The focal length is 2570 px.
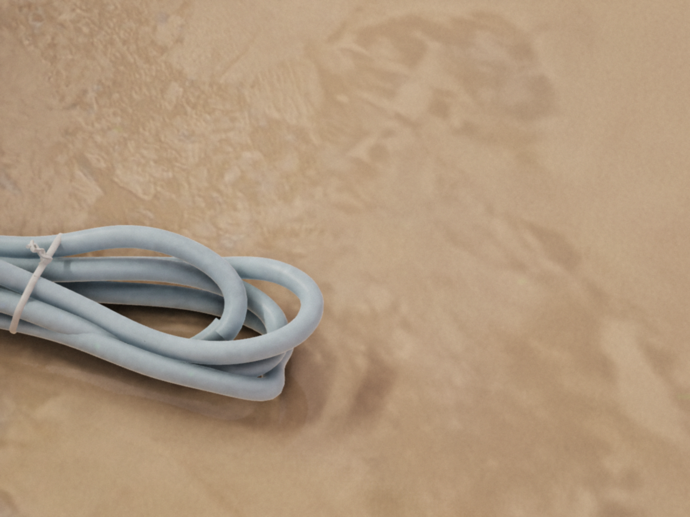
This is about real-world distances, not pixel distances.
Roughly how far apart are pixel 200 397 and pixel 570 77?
0.664 ft

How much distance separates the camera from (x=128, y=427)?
78.9cm

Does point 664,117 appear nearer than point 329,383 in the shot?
No

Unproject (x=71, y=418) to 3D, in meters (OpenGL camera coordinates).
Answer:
(-0.084, -0.049, -0.789)

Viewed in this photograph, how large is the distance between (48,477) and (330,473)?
0.281 ft

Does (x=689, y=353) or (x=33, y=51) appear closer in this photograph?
(x=689, y=353)

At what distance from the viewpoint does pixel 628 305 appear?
845mm

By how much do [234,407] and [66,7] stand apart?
0.19 metres

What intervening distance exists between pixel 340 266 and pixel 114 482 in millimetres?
117

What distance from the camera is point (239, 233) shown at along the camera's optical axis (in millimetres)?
849

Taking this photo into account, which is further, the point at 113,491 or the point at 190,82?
the point at 190,82

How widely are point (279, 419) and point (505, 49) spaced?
194 mm

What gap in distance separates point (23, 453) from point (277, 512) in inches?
3.11

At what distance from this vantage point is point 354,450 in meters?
0.79

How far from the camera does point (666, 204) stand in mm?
879

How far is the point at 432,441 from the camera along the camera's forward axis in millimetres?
798

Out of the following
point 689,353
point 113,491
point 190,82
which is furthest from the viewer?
point 190,82

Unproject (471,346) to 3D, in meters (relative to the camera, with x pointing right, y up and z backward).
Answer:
(0.041, -0.028, -0.826)

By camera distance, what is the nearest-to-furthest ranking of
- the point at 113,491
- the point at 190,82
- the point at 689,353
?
the point at 113,491 < the point at 689,353 < the point at 190,82

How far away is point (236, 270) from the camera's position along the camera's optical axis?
81.1cm

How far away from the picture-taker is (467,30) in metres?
0.93

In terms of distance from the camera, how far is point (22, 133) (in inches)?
34.20

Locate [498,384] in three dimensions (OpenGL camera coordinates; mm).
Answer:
(49, -40, -817)
